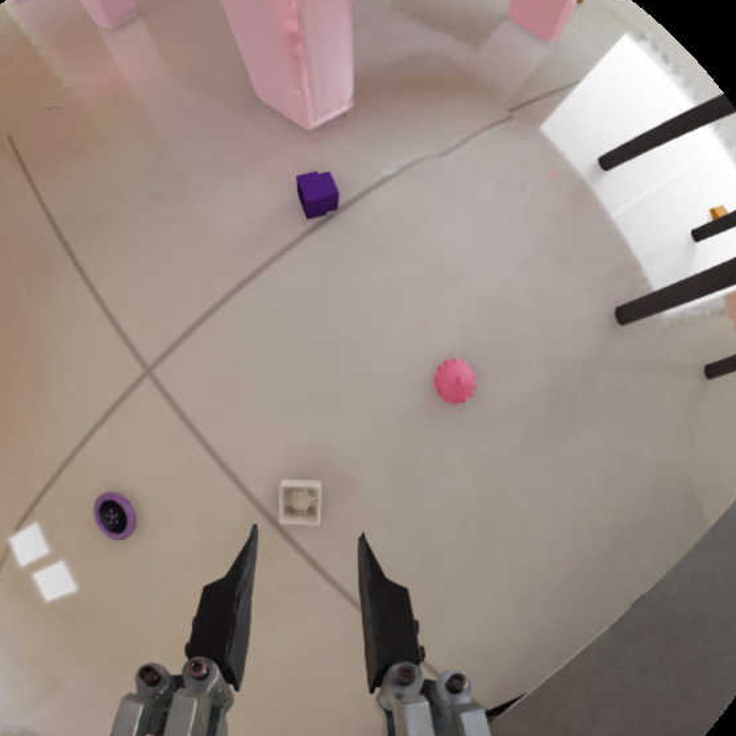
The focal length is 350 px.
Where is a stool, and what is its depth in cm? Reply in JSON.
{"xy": [616, 153], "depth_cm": 17.2}
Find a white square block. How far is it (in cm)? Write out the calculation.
Pixel: (303, 498)
Opposite edges: (300, 479), (300, 523)
Apparent size = 523 − 479 = 44 px
Real size ≈ 2.4 cm
Depth = focal length × real size ÷ apparent size = 350 × 2.4 ÷ 44 = 19.1 cm
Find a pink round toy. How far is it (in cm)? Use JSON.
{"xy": [454, 387], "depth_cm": 18.6}
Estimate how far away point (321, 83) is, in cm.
15.5
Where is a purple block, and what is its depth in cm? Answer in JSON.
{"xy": [327, 196], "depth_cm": 17.6}
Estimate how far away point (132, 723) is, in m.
0.05
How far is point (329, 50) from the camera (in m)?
0.13
